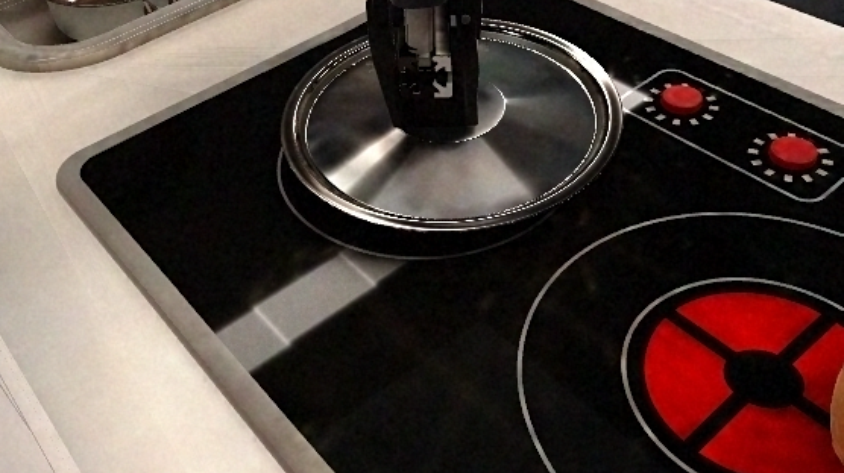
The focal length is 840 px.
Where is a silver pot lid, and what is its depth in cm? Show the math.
Position in the image: (387, 179)
Edges: (283, 152), (622, 104)
Apparent span = sqrt((622 - 283)^2 + (152 - 104)^2) = 342 px
Actual span ≈ 9.8 cm
Depth = focal length * actual span / apparent span = 840 * 9.8 / 342 = 24.1 cm
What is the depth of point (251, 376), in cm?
20.2
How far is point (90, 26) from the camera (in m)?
0.449
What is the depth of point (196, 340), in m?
0.212
